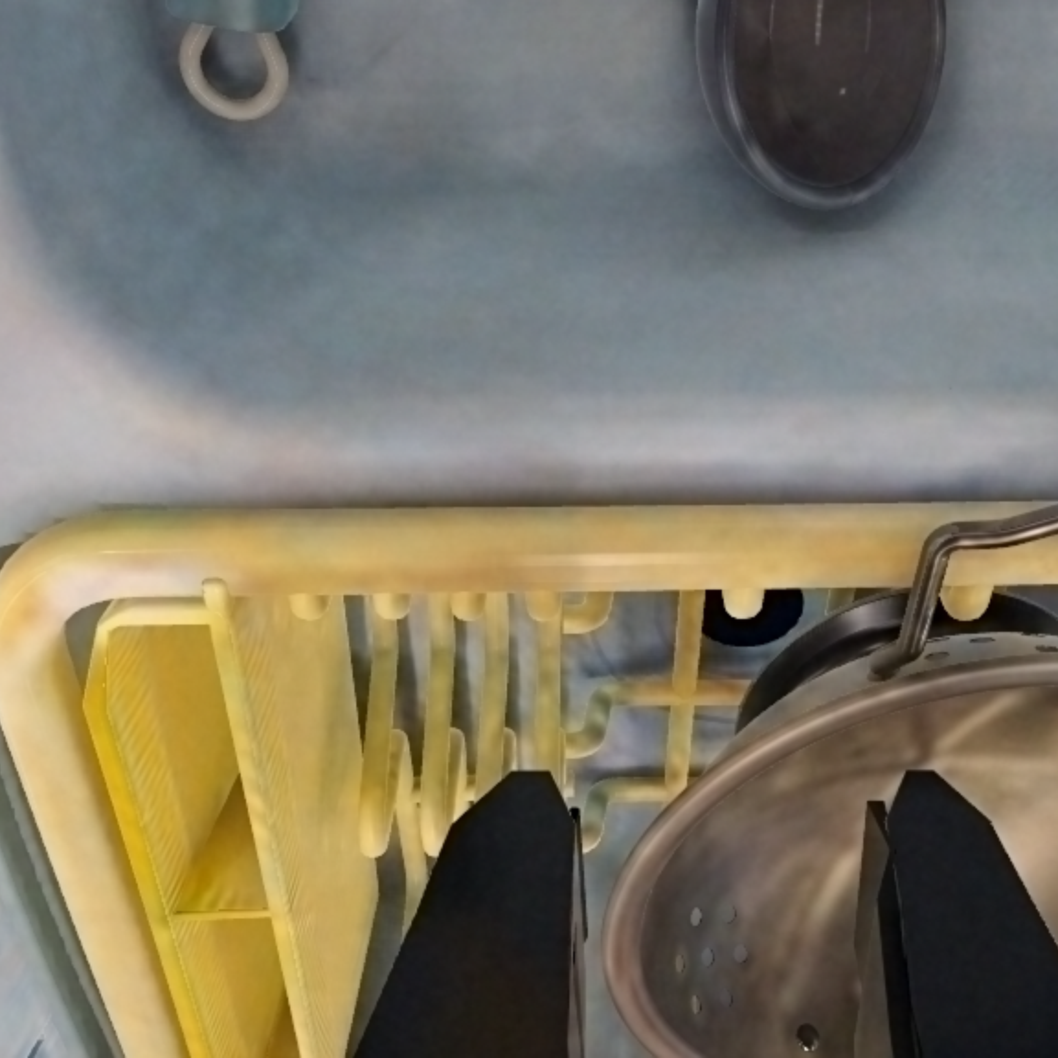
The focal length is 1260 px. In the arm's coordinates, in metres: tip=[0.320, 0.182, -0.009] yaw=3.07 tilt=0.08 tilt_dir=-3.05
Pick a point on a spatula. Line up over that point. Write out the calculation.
Spatula: at (234, 17)
Spot straight below the gripper: (651, 394)
Gap right in the picture: about -0.048 m
Gap up in the picture: about 0.059 m
Picture right, in the arm's axes = (cos(yaw), sin(yaw)) = (cos(3.07), sin(3.07)) = (-0.997, 0.072)
Picture up, in the arm's axes = (-sin(yaw), cos(yaw)) = (-0.072, -0.997)
Move = gap right * picture right + gap up * picture up = -0.048 * (-0.997, 0.072) + 0.059 * (-0.072, -0.997) = (0.044, -0.062) m
New position = tip + move = (0.320, 0.182) + (0.044, -0.062) = (0.364, 0.120) m
Length of the move = sqrt(0.044^2 + (-0.062)^2) = 0.076 m
Lined up before the move (within 0.02 m)? 0.076 >= 0.02, so no
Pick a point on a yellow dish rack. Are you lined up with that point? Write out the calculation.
Yellow dish rack: at (136, 803)
Spot straight below the gripper: (651, 394)
Gap right in the picture: about -0.066 m
Gap up in the picture: about -0.020 m
Picture right, in the arm's axes = (cos(yaw), sin(yaw)) = (cos(3.07), sin(3.07)) = (-0.997, 0.072)
Picture up, in the arm's axes = (-sin(yaw), cos(yaw)) = (-0.072, -0.997)
Move = gap right * picture right + gap up * picture up = -0.066 * (-0.997, 0.072) + (-0.020) * (-0.072, -0.997) = (0.067, 0.015) m
New position = tip + move = (0.320, 0.182) + (0.067, 0.015) = (0.387, 0.197) m
Length of the move = sqrt(0.067^2 + 0.015^2) = 0.069 m
Lined up (within 0.02 m)? 0.069 >= 0.02, so no
